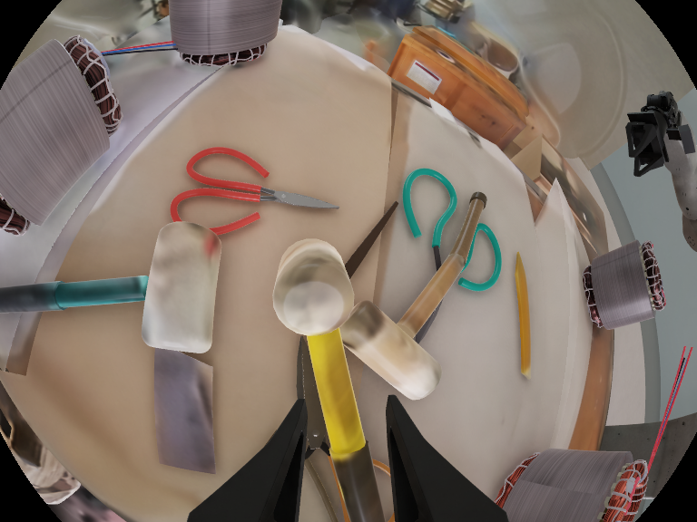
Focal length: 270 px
Operator: If I drew a straight line from the purple strip @ (x=191, y=388) to the wooden handled mallet @ (x=379, y=333), how long would it be in m? Format: JSON
Robot: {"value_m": 0.142}
Operator: How far is the spot at pixel (x=290, y=97) located from the teal handled mallet @ (x=167, y=298) in m? Format: JSON
Robot: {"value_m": 0.280}
Operator: Could you work out the distance between the red handled scissors @ (x=248, y=159) and the spot at pixel (x=540, y=259) in m? Format: JSON
Robot: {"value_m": 0.415}
Operator: Less than 0.094 m from the camera: is that where the teal handled mallet @ (x=167, y=298) is? Format: JSON
Robot: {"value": false}
Operator: Estimate the real-world distance between the spot at pixel (x=494, y=152) and the spot at pixel (x=259, y=35). Use m. Format: JSON
Robot: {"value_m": 0.419}
